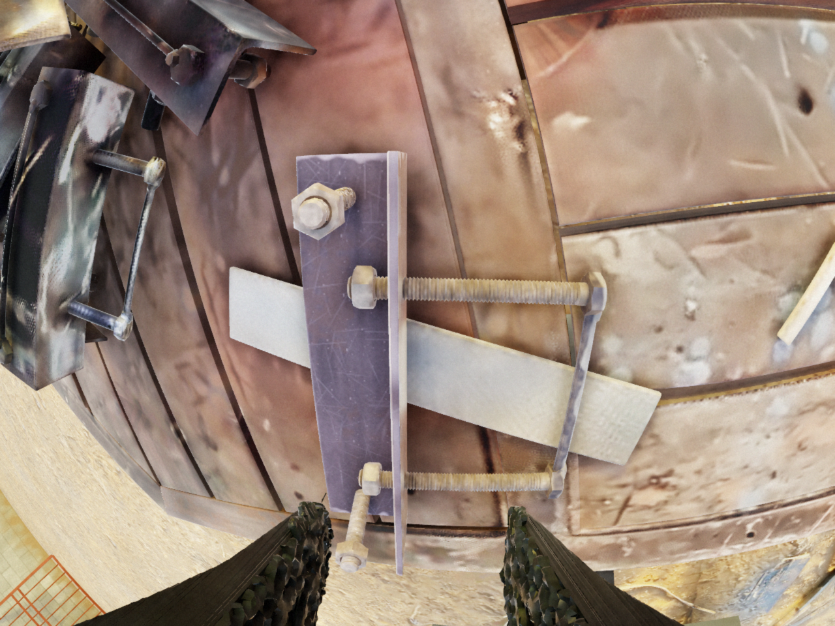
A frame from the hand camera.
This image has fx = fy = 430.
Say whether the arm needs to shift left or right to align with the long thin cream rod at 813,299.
right
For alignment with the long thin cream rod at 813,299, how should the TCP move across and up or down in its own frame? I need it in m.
right: 0.146 m, then up: 0.046 m
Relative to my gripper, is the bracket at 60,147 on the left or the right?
left
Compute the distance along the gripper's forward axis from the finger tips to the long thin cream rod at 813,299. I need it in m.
0.042 m
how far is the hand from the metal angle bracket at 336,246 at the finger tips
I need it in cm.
10.0 cm
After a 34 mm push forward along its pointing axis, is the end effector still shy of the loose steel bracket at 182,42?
yes
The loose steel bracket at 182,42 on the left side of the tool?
yes
